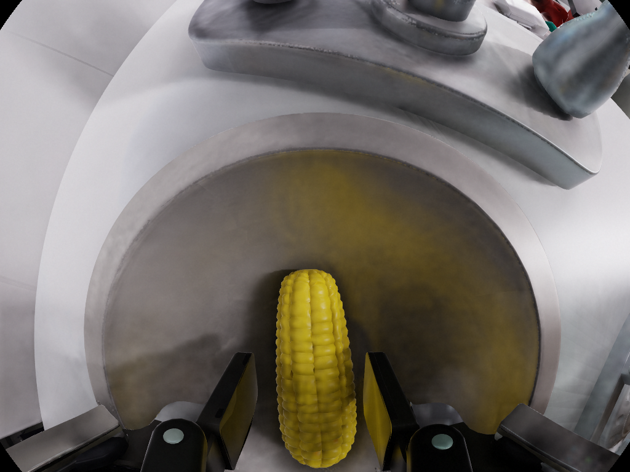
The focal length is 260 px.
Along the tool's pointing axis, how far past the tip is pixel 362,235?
2cm
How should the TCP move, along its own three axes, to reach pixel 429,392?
5cm to the right / 2cm down / 1cm forward
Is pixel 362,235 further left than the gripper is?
No
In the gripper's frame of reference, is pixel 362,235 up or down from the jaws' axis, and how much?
5cm up
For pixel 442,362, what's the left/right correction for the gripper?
6cm to the right
